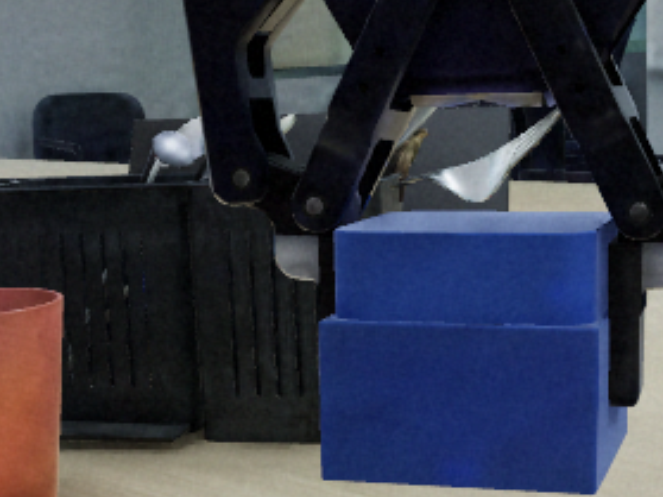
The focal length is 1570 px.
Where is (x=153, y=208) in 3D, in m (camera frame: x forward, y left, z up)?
(0.704, 0.080, 0.018)

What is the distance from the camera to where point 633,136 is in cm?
34.5

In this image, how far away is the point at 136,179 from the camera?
30.03 inches

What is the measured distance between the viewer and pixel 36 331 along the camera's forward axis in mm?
580

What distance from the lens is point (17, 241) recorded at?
0.72m

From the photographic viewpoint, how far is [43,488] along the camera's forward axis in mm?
594

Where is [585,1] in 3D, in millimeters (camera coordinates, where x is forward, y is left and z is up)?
(347, -56, 54)

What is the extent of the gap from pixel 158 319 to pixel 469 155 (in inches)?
12.04

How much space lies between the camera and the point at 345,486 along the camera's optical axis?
2.063 feet

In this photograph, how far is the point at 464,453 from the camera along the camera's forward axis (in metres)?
0.34

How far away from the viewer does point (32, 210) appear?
2.358 feet
